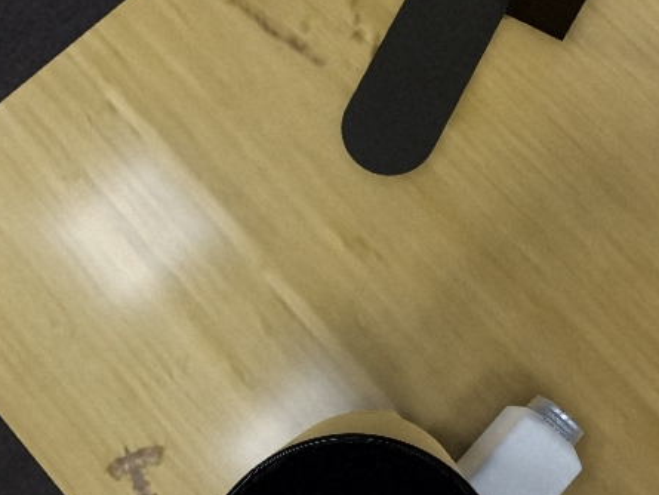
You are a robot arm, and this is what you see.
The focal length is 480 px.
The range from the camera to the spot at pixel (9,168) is 0.281 m.
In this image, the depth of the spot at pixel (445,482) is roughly 0.155 m.
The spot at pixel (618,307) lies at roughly 0.222 m from the camera.
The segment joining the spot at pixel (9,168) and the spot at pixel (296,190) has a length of 0.152 m.
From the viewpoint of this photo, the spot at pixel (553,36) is 0.253 m away.
